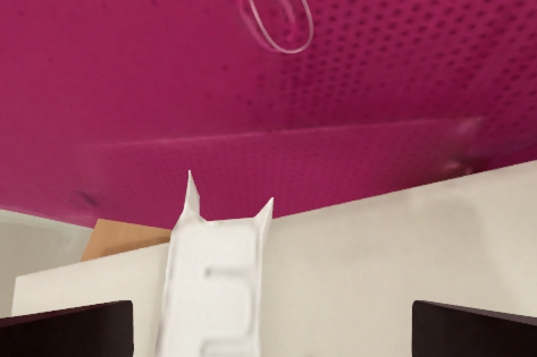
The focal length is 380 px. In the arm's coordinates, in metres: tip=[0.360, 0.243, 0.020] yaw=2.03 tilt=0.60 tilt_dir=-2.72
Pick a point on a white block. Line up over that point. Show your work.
White block: at (196, 295)
Spot straight below the gripper: (268, 343)
Offset right in the image ≈ -0.024 m
Offset up in the image ≈ 0.013 m
Image right, in the arm's axes = (cos(yaw), sin(yaw)) = (cos(2.03), sin(2.03)) = (-0.443, 0.896)
Image up, in the arm's axes = (-sin(yaw), cos(yaw)) = (-0.896, -0.443)
Move = offset right × image right + offset up × image up = -0.024 × (-0.443, 0.896) + 0.013 × (-0.896, -0.443) = (-0.001, -0.027) m
New position = tip + move = (0.360, 0.243) + (-0.001, -0.027) = (0.359, 0.216) m
Length of the move = √((-0.001)² + (-0.027)²) = 0.027 m
Lined up before the move (within 0.02 m)? 0.027 ≥ 0.02, so no
